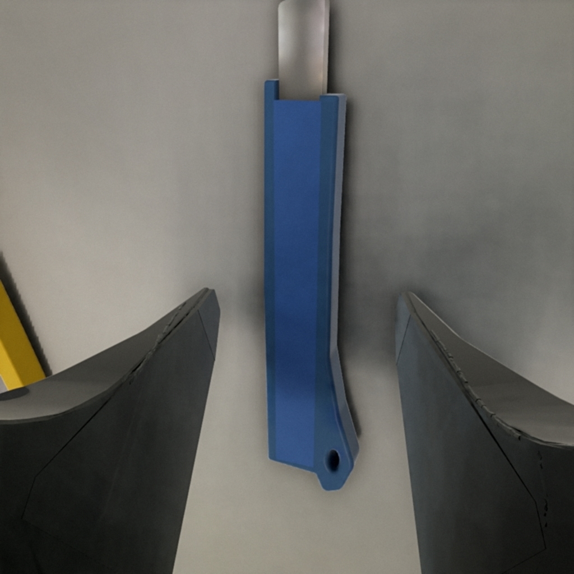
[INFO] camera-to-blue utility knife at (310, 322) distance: 15.2 centimetres
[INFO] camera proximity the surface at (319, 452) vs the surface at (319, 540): the surface at (319, 452)
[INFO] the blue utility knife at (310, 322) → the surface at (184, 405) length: 4.3 centimetres
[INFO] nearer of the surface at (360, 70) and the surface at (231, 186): the surface at (360, 70)
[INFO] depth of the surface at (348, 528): 19.0 centimetres
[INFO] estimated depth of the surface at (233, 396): 18.7 centimetres
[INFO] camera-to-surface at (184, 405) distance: 12.4 centimetres
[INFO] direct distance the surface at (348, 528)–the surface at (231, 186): 11.6 centimetres
